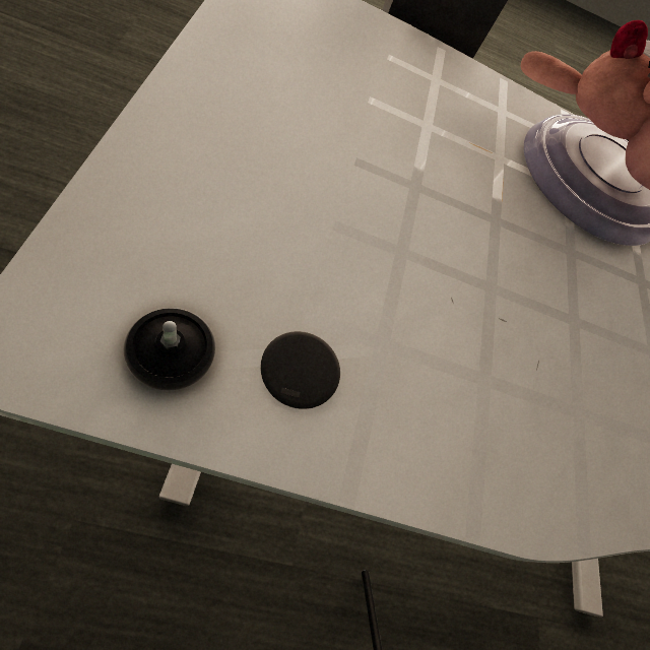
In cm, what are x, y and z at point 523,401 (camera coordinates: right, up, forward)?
(16.1, -6.2, 35.0)

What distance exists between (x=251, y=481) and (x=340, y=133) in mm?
334

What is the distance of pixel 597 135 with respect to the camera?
0.514 m

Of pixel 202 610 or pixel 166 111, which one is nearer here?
pixel 166 111

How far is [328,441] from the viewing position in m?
0.291

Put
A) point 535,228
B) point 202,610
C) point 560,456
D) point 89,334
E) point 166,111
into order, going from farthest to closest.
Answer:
point 202,610 → point 535,228 → point 166,111 → point 560,456 → point 89,334

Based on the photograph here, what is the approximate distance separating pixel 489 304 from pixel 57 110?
1327mm

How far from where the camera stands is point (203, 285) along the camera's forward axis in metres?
0.314

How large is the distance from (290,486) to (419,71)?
492mm

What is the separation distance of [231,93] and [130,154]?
123mm

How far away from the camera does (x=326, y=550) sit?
2.965ft

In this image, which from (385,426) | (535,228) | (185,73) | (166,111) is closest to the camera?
(385,426)

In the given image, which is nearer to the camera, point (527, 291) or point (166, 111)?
point (166, 111)

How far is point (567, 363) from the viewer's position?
38.2cm

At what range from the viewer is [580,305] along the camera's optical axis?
0.419 metres

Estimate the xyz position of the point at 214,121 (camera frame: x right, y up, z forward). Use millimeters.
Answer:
(-99, 182, 388)

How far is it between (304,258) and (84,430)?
195 millimetres

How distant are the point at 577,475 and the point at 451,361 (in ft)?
0.422

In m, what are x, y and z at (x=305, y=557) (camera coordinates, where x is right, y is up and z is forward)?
(-0.041, -0.476, 0.887)

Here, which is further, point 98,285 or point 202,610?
point 202,610

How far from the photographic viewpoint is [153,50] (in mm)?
1401

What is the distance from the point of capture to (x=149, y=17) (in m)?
1.463

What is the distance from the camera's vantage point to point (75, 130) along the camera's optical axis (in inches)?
46.49
